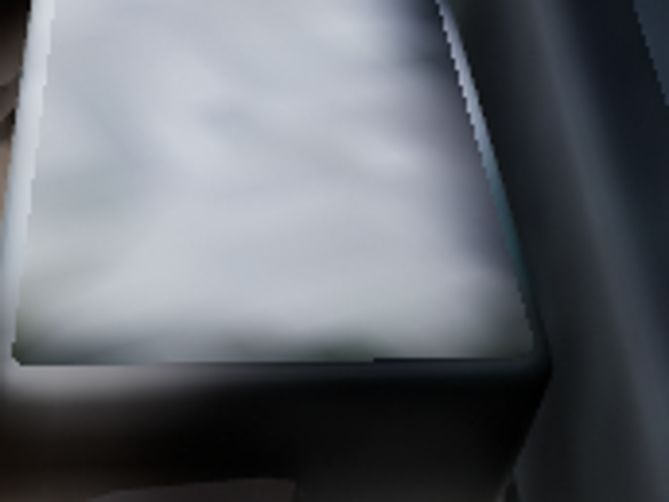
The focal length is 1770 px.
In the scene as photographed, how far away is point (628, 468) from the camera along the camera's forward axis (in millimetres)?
112

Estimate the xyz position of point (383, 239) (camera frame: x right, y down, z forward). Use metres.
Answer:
(0.004, -0.001, 0.134)

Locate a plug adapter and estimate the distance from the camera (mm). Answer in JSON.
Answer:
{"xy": [208, 215], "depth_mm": 132}

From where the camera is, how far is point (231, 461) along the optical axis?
12.7 cm

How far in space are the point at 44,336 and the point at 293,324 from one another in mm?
18

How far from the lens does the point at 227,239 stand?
13.1 centimetres

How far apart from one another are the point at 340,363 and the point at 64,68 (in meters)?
0.04

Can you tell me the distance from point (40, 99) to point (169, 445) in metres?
0.03

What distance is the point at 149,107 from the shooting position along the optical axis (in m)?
0.14

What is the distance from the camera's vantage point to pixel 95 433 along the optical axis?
122 mm

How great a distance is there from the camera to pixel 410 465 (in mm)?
131

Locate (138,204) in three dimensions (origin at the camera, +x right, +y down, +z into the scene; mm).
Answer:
(-15, -3, 132)

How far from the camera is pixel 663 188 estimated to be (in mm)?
115

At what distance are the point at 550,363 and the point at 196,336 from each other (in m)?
0.03

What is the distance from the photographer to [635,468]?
0.11m
